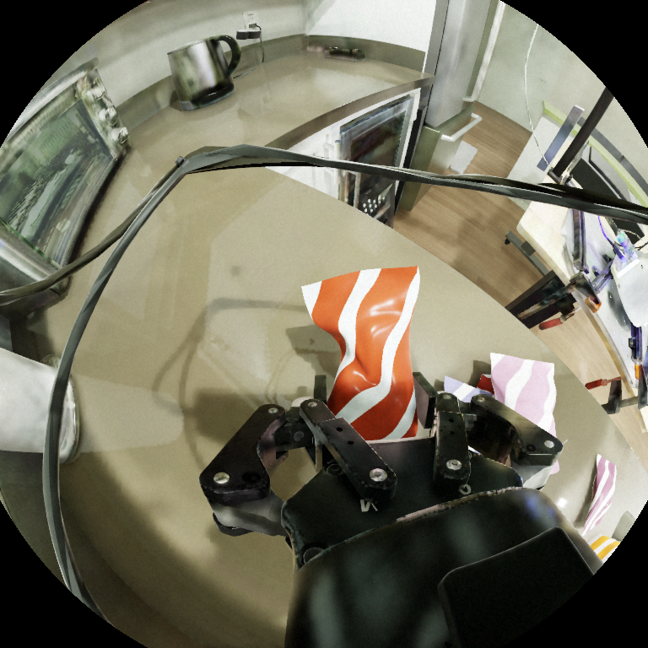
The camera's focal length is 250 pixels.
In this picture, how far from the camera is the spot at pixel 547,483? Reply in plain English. About 17.6 cm from the camera.
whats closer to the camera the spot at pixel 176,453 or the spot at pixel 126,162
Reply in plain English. It's the spot at pixel 176,453.
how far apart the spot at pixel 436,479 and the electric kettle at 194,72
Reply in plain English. Around 83.1 cm.
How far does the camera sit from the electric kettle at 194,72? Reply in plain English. Around 35.6 cm.
